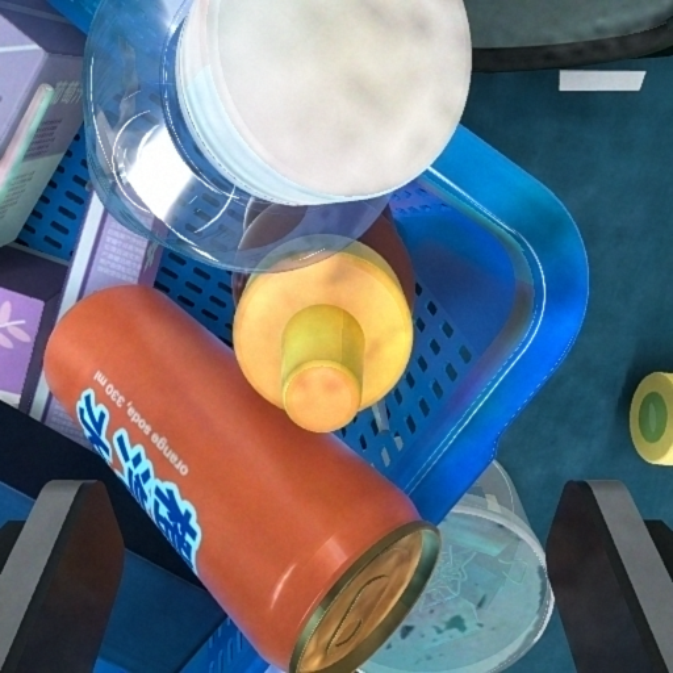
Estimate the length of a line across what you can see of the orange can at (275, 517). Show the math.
Actual size ~ 14.8 cm
Opposite edges: (68, 310), (391, 633)
Size in the image = sqrt((391 - 68)**2 + (633 - 310)**2) = 457 px
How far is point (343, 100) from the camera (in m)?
0.070
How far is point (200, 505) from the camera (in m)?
0.165
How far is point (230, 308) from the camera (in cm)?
27.8
